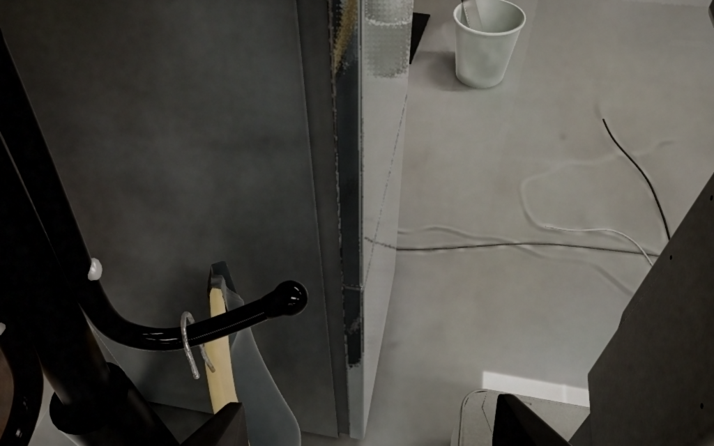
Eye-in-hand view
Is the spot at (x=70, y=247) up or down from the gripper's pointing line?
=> Shift down.
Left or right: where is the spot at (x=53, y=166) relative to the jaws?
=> Left.
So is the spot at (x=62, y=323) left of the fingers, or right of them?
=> The answer is left.
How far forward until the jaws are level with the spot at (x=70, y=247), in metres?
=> 0.146 metres ahead.
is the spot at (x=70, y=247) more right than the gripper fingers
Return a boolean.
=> false
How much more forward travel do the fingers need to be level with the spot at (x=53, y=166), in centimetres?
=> Looks like 13.6 centimetres.
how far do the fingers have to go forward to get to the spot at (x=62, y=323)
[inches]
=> About 6.1 inches along the axis.
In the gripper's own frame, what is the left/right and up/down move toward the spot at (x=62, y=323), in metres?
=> It's 0.163 metres to the left and 0.086 metres down.
